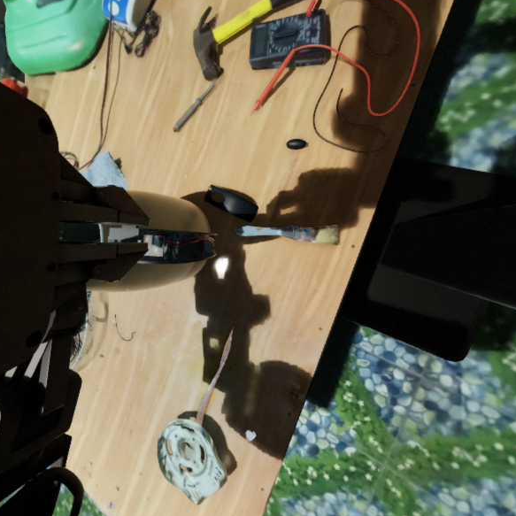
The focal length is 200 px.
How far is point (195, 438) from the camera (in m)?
0.34
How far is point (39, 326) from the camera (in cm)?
6.4
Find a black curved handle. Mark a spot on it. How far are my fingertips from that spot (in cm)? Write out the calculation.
Where the fingertips would meet: at (128, 234), depth ≈ 15.8 cm
Black curved handle: at (246, 206), depth ≈ 32.7 cm
Forward = object depth - fingertip depth = 32.7 - 15.8 = 16.9 cm
Right of the fingertips ≈ 10.6 cm
Down from the fingertips ≈ -4.1 cm
Distance = sqrt(forward^2 + right^2 + down^2) = sqrt(16.9^2 + 10.6^2 + (-4.1)^2) = 20.4 cm
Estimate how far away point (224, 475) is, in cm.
31.7
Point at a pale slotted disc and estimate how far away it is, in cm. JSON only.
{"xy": [189, 457], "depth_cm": 34.7}
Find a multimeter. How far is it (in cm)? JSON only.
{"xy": [297, 29], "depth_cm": 31.0}
